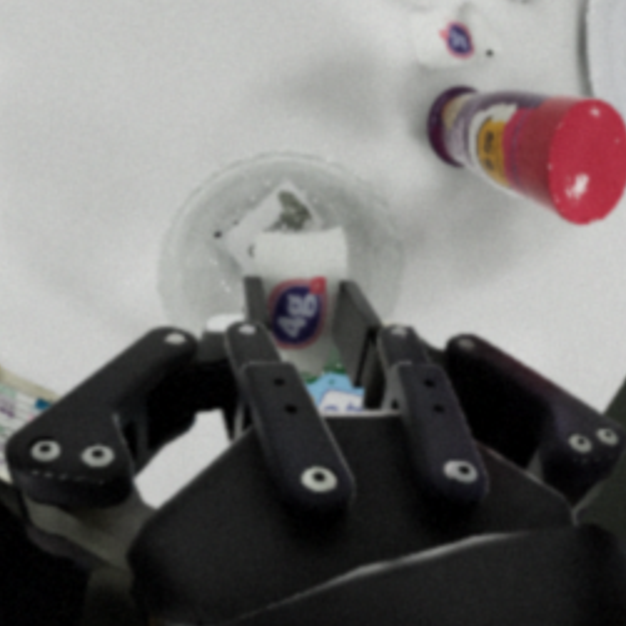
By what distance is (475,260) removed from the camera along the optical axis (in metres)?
0.311

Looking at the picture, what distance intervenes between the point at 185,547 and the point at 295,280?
0.109 m

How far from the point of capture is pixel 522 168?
176 mm

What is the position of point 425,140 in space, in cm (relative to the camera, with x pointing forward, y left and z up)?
(26.8, -7.0, 9.8)

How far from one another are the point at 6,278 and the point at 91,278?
58 mm

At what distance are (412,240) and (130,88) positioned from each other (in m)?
0.189

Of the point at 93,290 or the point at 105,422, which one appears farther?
the point at 93,290

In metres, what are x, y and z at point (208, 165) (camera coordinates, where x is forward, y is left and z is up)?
(0.250, 0.056, 0.081)

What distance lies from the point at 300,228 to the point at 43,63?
0.171 metres

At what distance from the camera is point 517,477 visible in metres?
0.089

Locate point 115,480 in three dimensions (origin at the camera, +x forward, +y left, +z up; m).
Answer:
(0.072, 0.031, -0.029)

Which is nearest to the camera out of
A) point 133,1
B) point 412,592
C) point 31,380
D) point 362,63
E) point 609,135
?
point 412,592

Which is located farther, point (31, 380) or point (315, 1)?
point (31, 380)

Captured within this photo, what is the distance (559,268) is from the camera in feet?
1.081

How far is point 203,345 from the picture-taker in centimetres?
12.3

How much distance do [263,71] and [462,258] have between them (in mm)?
172

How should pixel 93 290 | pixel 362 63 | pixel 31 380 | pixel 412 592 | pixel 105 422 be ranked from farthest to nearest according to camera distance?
1. pixel 31 380
2. pixel 93 290
3. pixel 362 63
4. pixel 105 422
5. pixel 412 592

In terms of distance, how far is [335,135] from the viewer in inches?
10.10

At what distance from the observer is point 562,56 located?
0.259 meters

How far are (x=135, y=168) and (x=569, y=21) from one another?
0.297m

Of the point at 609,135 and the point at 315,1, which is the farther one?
the point at 315,1

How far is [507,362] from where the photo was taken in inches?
4.86

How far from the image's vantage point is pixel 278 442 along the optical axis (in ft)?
0.264
